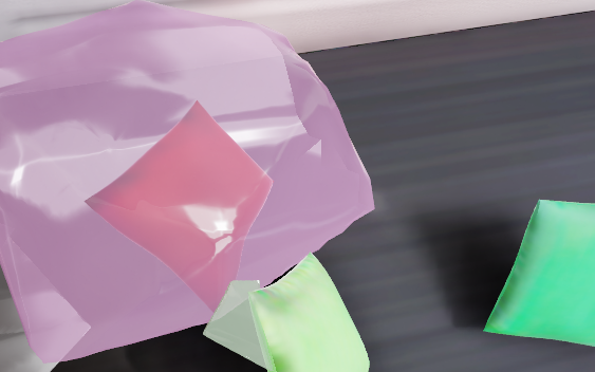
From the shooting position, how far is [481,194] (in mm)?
231

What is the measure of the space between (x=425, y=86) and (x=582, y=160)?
7.4 centimetres

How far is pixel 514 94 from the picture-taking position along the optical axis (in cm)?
24.6

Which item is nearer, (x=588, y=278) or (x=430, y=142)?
(x=588, y=278)

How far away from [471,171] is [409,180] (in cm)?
2.7

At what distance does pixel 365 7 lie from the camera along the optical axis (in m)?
0.224

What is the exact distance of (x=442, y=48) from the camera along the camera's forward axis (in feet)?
0.815

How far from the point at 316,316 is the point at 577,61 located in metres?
0.176

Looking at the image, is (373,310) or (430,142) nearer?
(373,310)

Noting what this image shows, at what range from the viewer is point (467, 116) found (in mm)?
240

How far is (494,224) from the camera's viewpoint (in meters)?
0.228

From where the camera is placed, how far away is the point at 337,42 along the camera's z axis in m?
0.246

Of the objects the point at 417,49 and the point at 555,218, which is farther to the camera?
the point at 417,49

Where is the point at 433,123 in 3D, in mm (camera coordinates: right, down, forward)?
(57, -26, 237)

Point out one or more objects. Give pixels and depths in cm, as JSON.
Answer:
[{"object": "translucent purple plastic bag", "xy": [162, 164], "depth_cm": 17.2}, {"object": "light green packet", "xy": [320, 329], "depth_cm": 16.6}]

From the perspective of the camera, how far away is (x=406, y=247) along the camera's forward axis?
22.1 cm

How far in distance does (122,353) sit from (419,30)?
179mm

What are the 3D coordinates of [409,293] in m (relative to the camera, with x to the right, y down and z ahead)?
(0.043, 0.041, 0.216)
